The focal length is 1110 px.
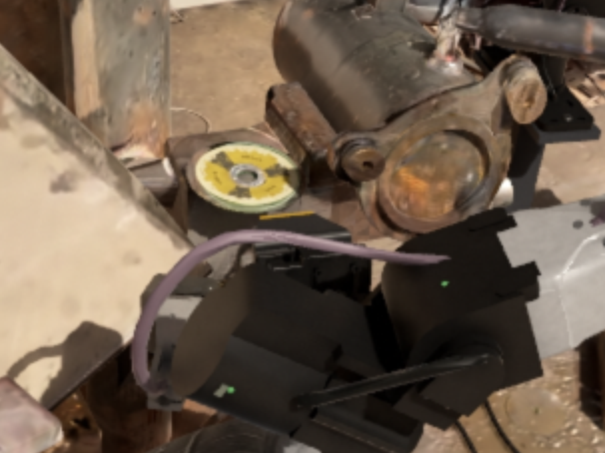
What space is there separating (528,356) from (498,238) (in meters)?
0.059

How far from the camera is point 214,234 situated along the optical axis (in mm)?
826

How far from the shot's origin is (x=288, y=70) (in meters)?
0.908

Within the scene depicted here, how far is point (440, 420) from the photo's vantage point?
54.0 cm

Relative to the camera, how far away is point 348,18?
854mm

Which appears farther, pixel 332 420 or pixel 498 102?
pixel 498 102

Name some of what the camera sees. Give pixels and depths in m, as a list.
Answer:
- dark metal cylinder (340, 46): 0.841 m
- yellow grinding disc (270, 164): 0.817 m

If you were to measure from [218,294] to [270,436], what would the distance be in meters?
0.198

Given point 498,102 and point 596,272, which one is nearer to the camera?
point 596,272

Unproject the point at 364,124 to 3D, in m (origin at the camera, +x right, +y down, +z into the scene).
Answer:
(0.044, -0.072, 0.790)

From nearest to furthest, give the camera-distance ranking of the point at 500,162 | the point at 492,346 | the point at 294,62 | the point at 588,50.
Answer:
the point at 492,346 < the point at 588,50 < the point at 500,162 < the point at 294,62

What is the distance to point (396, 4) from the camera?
33.67 inches

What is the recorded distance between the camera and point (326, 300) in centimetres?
55.5

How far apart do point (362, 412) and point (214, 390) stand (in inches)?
3.09

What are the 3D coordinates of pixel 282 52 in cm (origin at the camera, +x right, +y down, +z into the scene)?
(-1.6, -14.2, 91.5)

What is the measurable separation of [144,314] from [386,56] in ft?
1.115

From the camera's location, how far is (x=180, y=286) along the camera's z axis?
64.2 centimetres

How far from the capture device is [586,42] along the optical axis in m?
0.734
